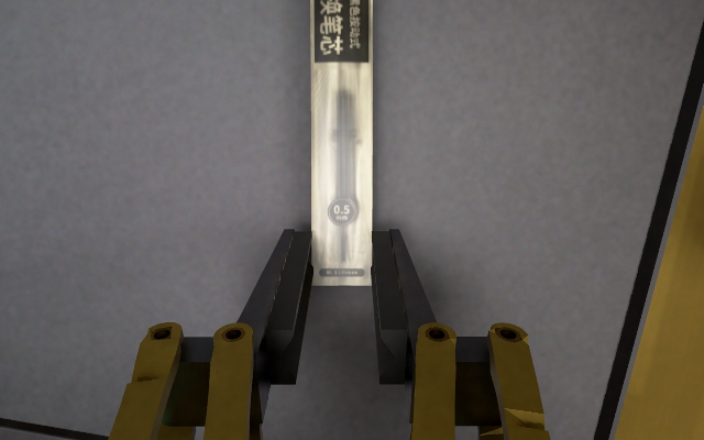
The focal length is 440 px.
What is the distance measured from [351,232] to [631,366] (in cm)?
16.1

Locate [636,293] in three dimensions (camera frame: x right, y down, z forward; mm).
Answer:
(147, 38, 225)

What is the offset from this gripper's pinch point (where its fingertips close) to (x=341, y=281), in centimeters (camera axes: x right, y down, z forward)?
(0.0, 1.2, 0.4)

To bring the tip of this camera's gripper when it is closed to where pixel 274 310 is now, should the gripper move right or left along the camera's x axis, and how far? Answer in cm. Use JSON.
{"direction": "left", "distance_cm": 1.9}

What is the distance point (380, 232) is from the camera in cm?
18.3

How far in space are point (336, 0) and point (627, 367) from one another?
22.6cm

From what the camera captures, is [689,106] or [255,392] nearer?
[255,392]

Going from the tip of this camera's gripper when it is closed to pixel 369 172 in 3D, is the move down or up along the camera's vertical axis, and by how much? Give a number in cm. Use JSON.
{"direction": "up", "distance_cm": 3.5}

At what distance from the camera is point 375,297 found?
16.7 cm

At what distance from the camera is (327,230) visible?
0.623 ft

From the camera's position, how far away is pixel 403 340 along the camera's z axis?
12.4cm

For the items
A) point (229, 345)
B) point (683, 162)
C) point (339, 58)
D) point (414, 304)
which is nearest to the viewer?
point (229, 345)

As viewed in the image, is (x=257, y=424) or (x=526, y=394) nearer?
(x=526, y=394)

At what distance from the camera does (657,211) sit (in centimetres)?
22.2

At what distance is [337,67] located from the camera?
186mm

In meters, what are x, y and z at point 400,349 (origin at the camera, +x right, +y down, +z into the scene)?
(0.014, 0.037, 0.126)

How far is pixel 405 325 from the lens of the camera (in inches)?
4.92

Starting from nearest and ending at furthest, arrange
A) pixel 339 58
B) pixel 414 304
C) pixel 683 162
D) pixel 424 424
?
1. pixel 424 424
2. pixel 414 304
3. pixel 339 58
4. pixel 683 162

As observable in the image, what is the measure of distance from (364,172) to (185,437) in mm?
118

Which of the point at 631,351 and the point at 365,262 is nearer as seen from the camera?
the point at 365,262

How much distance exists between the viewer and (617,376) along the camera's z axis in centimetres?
22.7

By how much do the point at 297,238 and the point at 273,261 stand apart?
2.2 cm

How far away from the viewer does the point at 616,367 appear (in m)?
0.229

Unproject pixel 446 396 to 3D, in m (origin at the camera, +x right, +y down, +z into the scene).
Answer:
(0.020, 0.038, 0.093)

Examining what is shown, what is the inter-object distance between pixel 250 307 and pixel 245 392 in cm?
4.0

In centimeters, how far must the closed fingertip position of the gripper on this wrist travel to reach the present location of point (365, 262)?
1.2
